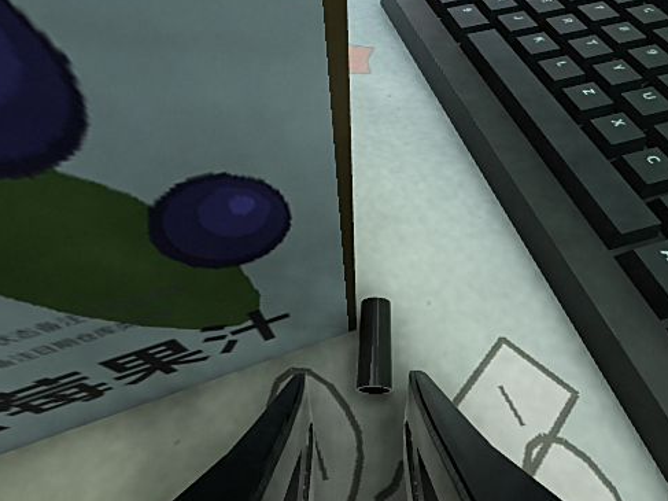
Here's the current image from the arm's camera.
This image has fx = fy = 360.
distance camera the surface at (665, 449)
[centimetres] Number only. 7.9
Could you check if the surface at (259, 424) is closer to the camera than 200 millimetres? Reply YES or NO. YES.
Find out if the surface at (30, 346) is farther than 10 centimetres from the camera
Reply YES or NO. NO.
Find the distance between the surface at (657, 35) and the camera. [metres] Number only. 0.148
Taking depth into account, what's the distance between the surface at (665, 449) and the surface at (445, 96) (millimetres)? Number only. 146
